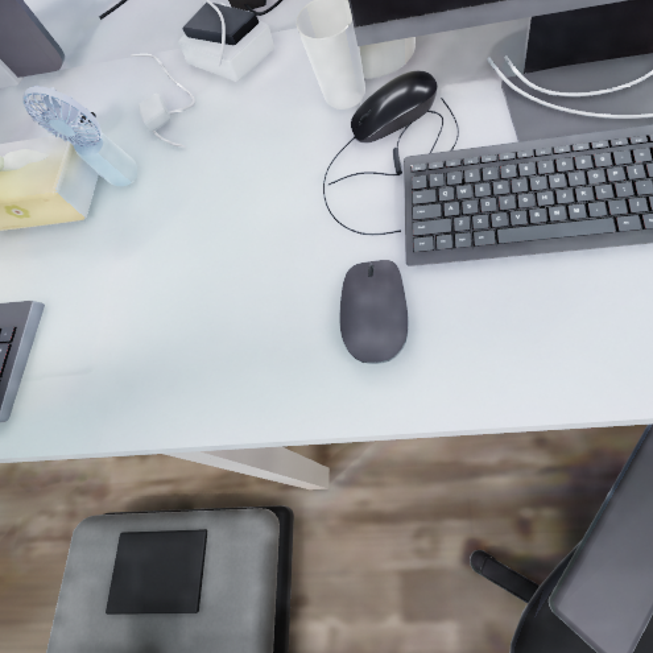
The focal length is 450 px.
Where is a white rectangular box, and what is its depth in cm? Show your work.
Position in the image: (260, 41)
Endpoints: (187, 62), (274, 45)
Apparent size = √((274 - 187)² + (62 - 45)²) = 89 px
True size ≈ 13.3 cm
Distance from the camera = focal length · true size / apparent size = 450 · 13.3 / 89 = 67.2 cm
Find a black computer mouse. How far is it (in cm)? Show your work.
Position in the image: (410, 95)
Endpoints: (363, 102), (440, 113)
Apparent size = √((440 - 363)² + (113 - 102)²) = 78 px
True size ≈ 9.3 cm
Distance from the camera = focal length · true size / apparent size = 450 · 9.3 / 78 = 53.7 cm
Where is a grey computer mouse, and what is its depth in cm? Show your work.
Position in the image: (363, 329)
Endpoints: (339, 315), (407, 309)
Apparent size = √((407 - 339)² + (315 - 309)²) = 68 px
True size ≈ 6.4 cm
Distance from the camera = focal length · true size / apparent size = 450 · 6.4 / 68 = 42.4 cm
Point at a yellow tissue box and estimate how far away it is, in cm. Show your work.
Position in the image: (32, 168)
Endpoints: (23, 141), (34, 226)
Apparent size = √((34 - 23)² + (226 - 141)²) = 86 px
True size ≈ 10.7 cm
Distance from the camera = focal length · true size / apparent size = 450 · 10.7 / 86 = 56.0 cm
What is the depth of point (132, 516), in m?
1.000
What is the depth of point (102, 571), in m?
0.944
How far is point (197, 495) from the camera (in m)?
1.170
